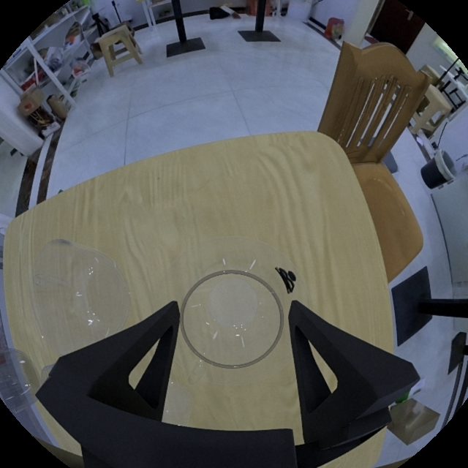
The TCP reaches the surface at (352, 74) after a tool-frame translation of 221mm to the right, 274mm up and 257mm forward.
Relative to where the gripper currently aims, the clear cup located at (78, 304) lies 176mm to the left and 54mm down.
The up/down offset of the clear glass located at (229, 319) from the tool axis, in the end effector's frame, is 46mm down.
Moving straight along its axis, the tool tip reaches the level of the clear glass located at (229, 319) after 36mm.
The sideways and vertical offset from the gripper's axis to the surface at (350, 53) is 204mm to the right and 306mm up.
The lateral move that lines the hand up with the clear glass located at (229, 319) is 5mm to the left.
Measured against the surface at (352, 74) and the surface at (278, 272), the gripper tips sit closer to the surface at (278, 272).
